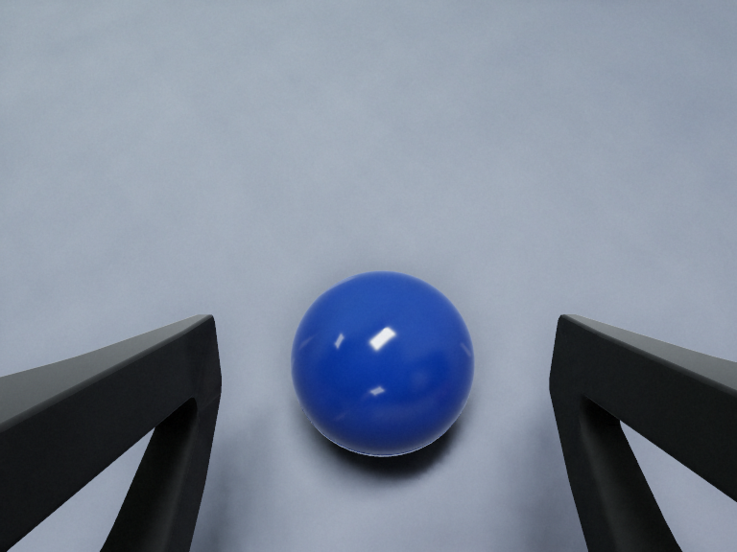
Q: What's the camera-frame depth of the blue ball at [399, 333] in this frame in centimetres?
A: 10.7 cm from the camera.
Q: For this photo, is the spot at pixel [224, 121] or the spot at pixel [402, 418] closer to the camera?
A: The spot at pixel [402, 418] is nearer.
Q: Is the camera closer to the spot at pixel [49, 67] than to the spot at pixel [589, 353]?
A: No
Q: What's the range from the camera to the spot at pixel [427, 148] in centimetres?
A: About 16.6 cm from the camera.
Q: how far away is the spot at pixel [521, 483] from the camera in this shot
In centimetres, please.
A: The camera is 13.0 cm from the spot at pixel [521, 483].
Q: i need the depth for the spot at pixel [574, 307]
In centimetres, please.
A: The spot at pixel [574, 307] sits about 14.6 cm away.
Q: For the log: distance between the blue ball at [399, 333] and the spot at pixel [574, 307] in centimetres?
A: Best guess: 5.7 cm.
